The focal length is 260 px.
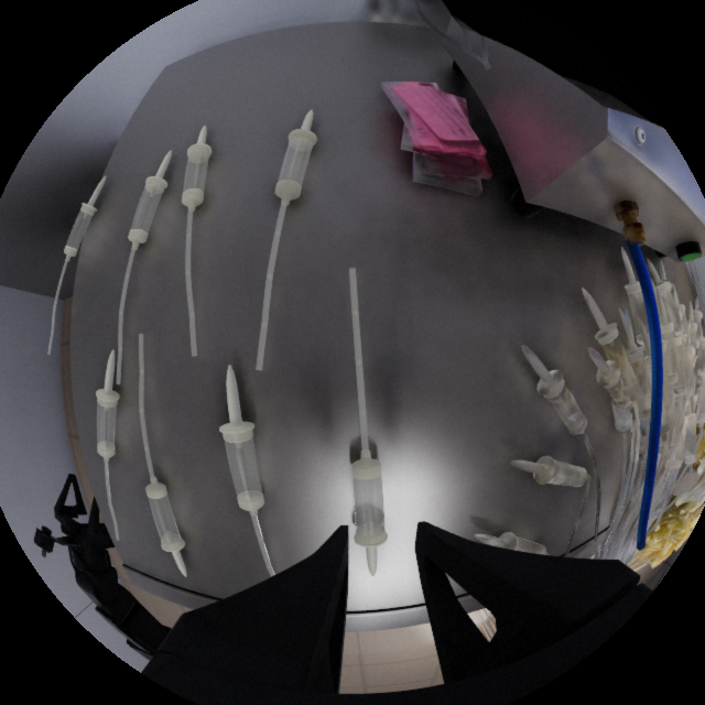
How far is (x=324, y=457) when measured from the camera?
12.6 cm

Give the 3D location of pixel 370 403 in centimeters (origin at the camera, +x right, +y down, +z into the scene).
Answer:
(0.9, 2.5, 12.7)

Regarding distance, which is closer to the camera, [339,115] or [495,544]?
[495,544]

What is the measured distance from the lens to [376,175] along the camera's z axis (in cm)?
13.1

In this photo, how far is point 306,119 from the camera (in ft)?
0.391

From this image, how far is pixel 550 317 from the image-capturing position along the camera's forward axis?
0.129 metres

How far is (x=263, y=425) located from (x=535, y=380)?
0.153m

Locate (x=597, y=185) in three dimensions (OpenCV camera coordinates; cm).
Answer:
(12.5, -8.5, 7.3)

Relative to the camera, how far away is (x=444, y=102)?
0.112 metres

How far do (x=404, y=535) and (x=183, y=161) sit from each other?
291mm

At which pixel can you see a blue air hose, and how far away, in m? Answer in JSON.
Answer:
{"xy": [643, 282], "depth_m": 0.080}

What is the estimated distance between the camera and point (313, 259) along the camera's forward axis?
129mm

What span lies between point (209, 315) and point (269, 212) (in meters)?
0.066

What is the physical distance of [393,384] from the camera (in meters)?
0.127

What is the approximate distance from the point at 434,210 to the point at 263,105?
0.527ft

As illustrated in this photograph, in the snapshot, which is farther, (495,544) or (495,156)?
(495,156)

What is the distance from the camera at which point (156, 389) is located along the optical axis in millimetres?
126
